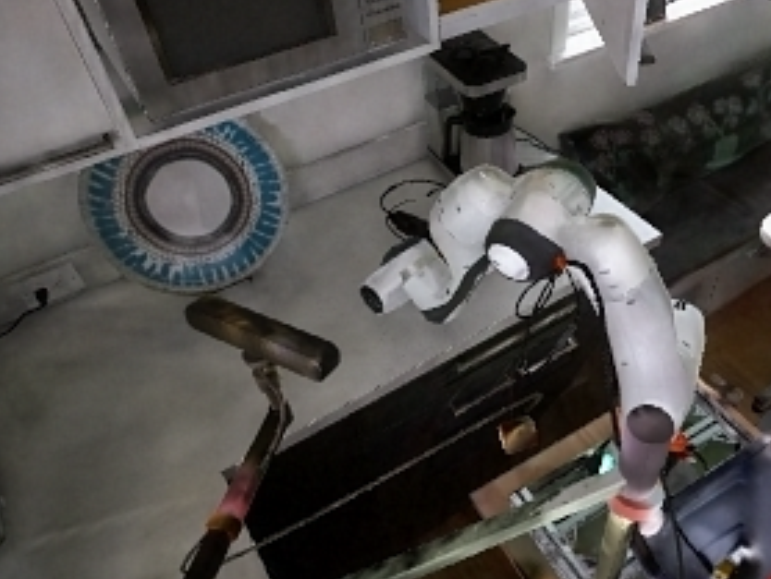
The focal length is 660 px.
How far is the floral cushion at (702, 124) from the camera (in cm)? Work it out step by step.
True size ≈ 30.7 cm
Opposite edges: (688, 89), (720, 168)
Size in pixels = sqrt((720 - 688)^2 + (168 - 89)^2) = 85 px
Depth = focal length * true size / size in pixels = 660 * 30.7 / 85 = 238.4 cm
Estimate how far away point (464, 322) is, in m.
1.441
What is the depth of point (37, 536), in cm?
112.4
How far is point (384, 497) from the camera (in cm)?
164.3
